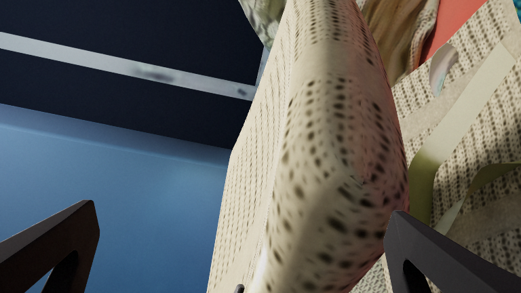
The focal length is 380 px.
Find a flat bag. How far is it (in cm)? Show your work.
Pixel: (437, 76)
Edges: (430, 86), (451, 45)
Size in the image = sqrt((451 - 430)**2 + (86 - 45)**2) = 46 px
Physical size ~ 6.5 cm
Distance = focal length * physical size / size in the image = 380 * 6.5 / 46 = 53.7 cm
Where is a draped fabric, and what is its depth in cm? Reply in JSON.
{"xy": [256, 14], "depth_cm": 101.8}
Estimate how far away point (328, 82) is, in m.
0.171
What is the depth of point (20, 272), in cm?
7.7
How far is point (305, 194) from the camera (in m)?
0.144
